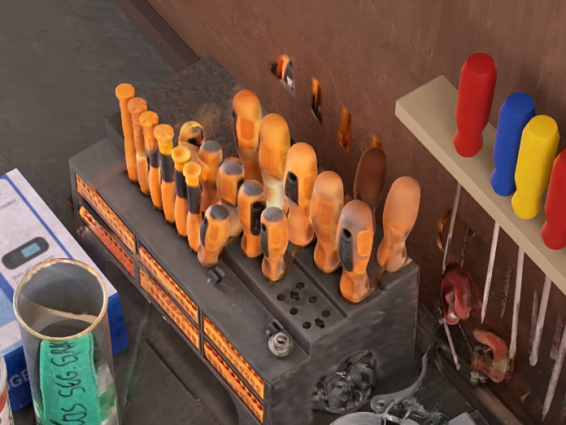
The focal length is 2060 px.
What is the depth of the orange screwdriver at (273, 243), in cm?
152.6
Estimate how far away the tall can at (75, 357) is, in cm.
153.3
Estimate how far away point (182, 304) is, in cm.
157.0
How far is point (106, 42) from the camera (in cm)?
184.2
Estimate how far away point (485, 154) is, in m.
1.403
